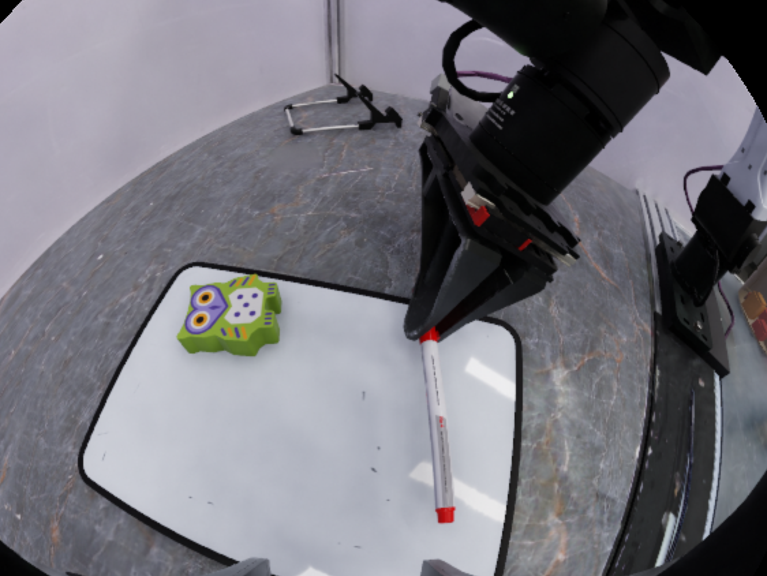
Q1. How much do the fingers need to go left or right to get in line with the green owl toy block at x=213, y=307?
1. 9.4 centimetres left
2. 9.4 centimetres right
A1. 1.

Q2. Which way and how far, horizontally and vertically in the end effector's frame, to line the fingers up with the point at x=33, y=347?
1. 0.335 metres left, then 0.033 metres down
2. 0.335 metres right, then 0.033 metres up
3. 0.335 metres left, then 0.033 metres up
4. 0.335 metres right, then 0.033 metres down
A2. 3.

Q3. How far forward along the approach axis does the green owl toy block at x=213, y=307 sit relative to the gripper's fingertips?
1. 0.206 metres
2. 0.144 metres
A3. 2.

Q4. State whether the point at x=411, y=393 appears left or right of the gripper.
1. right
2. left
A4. 1.

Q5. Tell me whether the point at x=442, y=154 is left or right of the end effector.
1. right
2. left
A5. 1.

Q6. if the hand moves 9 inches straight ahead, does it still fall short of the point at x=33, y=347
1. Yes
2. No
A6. 2.

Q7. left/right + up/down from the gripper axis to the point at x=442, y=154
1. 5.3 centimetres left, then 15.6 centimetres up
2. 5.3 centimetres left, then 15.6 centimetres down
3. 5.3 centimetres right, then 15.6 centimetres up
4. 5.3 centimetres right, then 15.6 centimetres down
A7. 3.

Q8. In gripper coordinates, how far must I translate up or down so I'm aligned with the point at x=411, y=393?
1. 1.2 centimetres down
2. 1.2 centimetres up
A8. 2.

